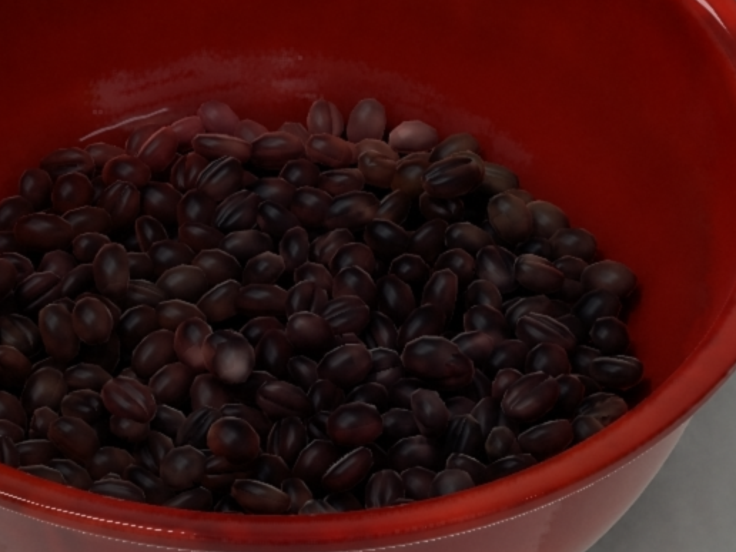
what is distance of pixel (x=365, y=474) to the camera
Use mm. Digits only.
592
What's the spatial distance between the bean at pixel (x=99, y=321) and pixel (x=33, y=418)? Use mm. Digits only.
20
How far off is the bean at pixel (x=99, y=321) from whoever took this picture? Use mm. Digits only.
611
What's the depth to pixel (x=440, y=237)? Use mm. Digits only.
633
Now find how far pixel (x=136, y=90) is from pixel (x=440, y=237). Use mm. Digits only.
62
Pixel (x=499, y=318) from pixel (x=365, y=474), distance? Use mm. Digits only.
41
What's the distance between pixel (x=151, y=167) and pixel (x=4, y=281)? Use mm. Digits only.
39
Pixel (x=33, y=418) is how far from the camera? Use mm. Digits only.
602
